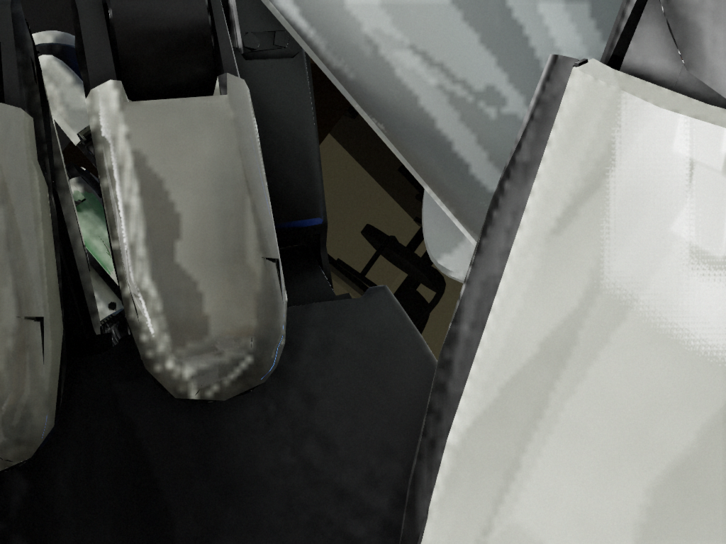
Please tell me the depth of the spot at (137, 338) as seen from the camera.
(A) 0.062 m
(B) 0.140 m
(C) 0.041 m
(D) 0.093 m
(A) 0.062 m
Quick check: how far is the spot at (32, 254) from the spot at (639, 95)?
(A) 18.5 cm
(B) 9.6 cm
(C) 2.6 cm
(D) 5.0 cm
(D) 5.0 cm
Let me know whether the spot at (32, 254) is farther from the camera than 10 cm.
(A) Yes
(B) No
(B) No
